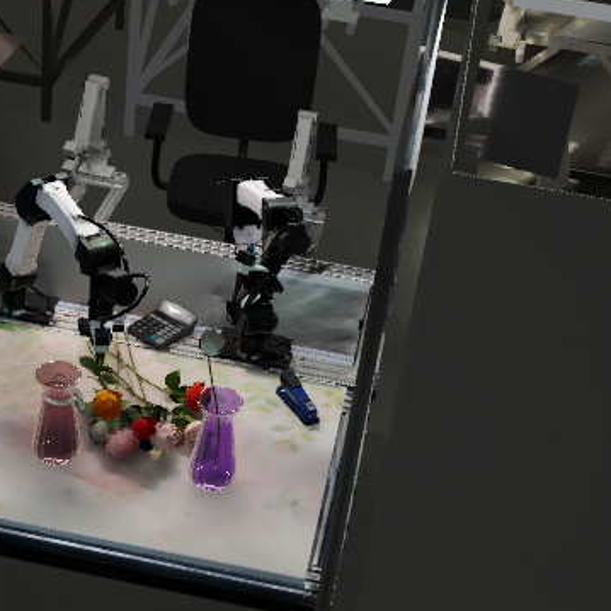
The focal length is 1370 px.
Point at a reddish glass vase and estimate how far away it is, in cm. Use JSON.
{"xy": [50, 422], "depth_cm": 291.1}
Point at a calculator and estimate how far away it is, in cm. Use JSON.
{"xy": [162, 336], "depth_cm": 340.9}
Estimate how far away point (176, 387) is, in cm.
321.8
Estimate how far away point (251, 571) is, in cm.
276.8
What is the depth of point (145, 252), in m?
3.79
